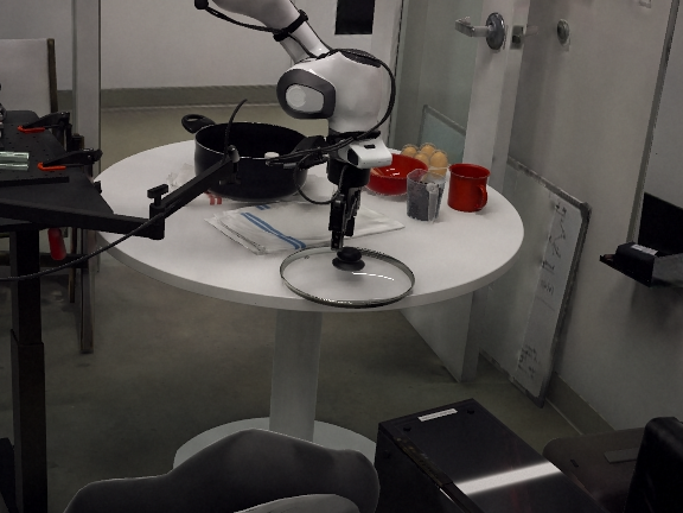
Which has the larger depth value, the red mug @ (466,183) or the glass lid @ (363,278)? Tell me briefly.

The red mug.

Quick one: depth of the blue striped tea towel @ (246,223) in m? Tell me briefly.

Looks like 2.3m.

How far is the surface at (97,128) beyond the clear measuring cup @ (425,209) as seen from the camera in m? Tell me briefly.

1.1m more distance.

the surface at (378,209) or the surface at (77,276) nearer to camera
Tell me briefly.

The surface at (378,209), it seems.

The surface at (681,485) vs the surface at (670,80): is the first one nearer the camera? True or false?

true

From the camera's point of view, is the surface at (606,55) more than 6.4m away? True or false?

false

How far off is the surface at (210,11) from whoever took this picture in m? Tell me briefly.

Maybe 2.1m.

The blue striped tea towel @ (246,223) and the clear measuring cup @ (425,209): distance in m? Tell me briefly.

Roughly 0.4m.

